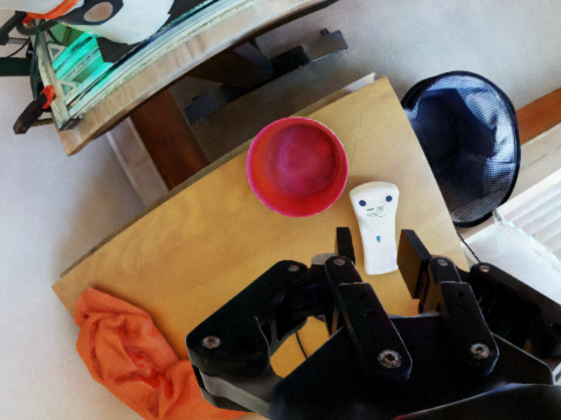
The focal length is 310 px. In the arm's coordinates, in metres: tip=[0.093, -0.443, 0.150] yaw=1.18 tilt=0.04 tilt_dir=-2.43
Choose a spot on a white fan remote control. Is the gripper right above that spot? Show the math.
White fan remote control: at (380, 205)
Where the gripper would land: (348, 164)
Offset right in the image ≈ 0.041 m
Offset up in the image ≈ -0.042 m
Image right, in the arm's axes = (cos(yaw), sin(yaw)) = (cos(1.18), sin(1.18)) = (0.381, 0.925)
Image up, in the arm's axes = (-sin(yaw), cos(yaw)) = (-0.925, 0.381)
Move = offset right × image right + offset up × image up = 0.041 × (0.381, 0.925) + (-0.042) × (-0.925, 0.381) = (0.054, 0.022) m
New position = tip + move = (0.093, -0.443) + (0.054, 0.022) = (0.147, -0.421) m
Length of the move = √(0.054² + 0.022²) = 0.058 m
Lined up (within 0.02 m)? 0.058 ≥ 0.02, so no
